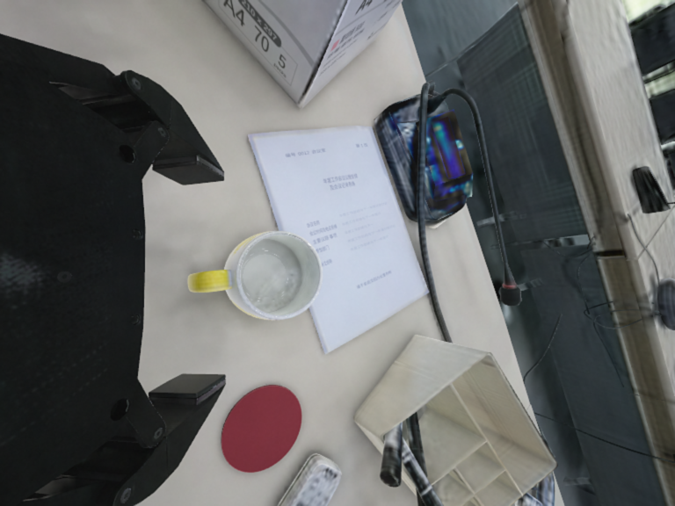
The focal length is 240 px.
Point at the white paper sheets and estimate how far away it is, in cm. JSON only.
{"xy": [313, 184], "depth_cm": 34.0}
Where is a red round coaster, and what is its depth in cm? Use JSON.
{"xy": [272, 409], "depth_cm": 28.5}
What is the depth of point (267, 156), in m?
0.312
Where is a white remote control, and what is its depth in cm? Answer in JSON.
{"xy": [321, 491], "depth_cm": 28.0}
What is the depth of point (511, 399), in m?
0.319
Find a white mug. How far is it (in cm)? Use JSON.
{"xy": [292, 271], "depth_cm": 30.7}
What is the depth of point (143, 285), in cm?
7.2
